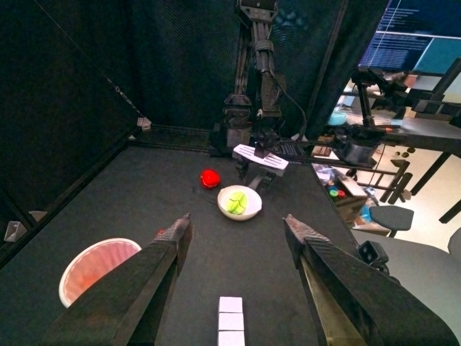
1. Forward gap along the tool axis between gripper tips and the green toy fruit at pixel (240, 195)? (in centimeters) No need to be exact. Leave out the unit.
31
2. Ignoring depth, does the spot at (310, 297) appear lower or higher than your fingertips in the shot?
lower
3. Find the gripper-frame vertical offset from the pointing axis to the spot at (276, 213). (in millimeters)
271 down
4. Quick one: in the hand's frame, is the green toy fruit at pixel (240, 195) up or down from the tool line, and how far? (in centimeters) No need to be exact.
22 down
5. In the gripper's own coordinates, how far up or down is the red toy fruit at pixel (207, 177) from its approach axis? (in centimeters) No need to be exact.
20 down
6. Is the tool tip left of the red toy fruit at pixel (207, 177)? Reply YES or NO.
NO
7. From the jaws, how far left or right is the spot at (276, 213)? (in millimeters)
123 right
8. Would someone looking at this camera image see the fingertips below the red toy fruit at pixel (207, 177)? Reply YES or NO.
YES
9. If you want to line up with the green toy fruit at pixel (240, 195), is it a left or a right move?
right
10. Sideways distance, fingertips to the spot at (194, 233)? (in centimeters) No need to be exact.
9 left
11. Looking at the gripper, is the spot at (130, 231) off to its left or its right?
left
